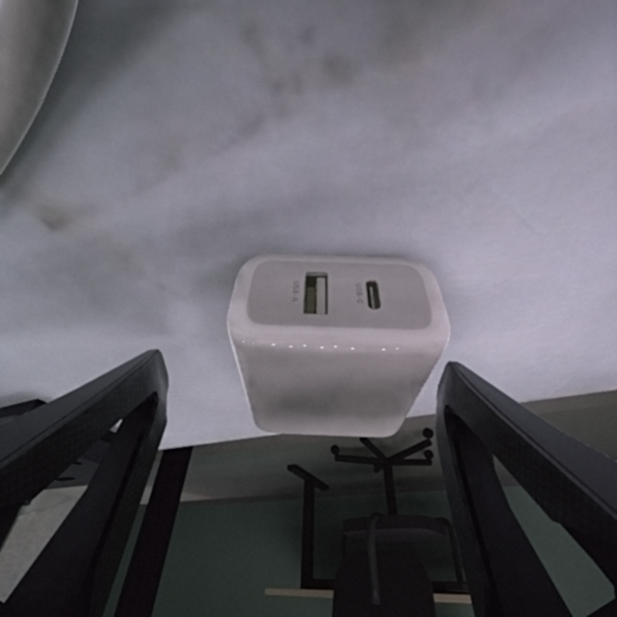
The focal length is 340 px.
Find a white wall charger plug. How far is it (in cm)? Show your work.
Position in the image: (332, 350)
Edges: (231, 342), (444, 349)
Size in pixels = √((444 - 231)² + (349 - 342)²) = 213 px
Actual size ≈ 4.2 cm
Distance = focal length · actual size / size in pixels = 340 · 4.2 / 213 = 6.7 cm
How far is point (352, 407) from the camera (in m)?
0.086
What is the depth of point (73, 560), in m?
0.072
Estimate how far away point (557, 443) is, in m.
0.060
